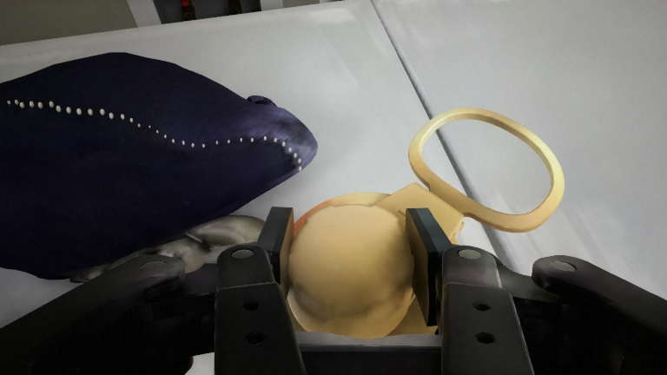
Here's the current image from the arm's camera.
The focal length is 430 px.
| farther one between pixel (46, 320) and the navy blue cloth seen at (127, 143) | The navy blue cloth seen at (127, 143). |
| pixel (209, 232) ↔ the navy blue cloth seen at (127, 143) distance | 10.7 centimetres. |
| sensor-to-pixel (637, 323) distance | 7.6 centimetres. |
